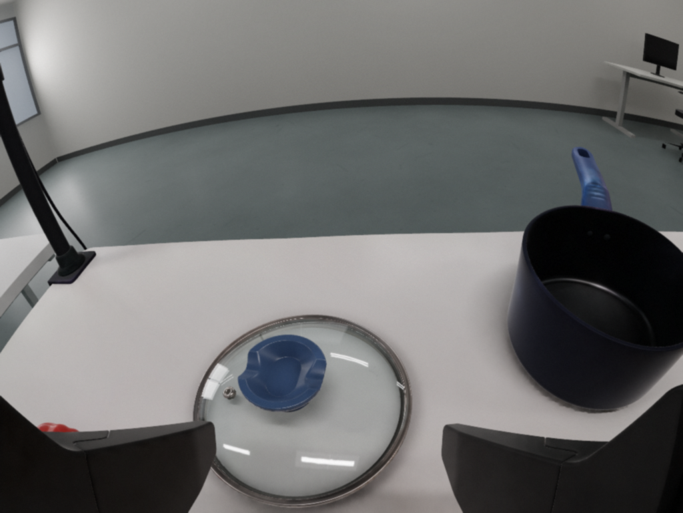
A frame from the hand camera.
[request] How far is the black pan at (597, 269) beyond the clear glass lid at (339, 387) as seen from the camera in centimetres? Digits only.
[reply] 6.1
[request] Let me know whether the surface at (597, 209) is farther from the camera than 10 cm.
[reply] yes
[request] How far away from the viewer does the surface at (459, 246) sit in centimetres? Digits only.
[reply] 39.0
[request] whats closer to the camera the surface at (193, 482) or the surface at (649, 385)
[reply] surface at (193, 482)
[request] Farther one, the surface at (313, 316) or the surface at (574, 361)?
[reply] surface at (313, 316)
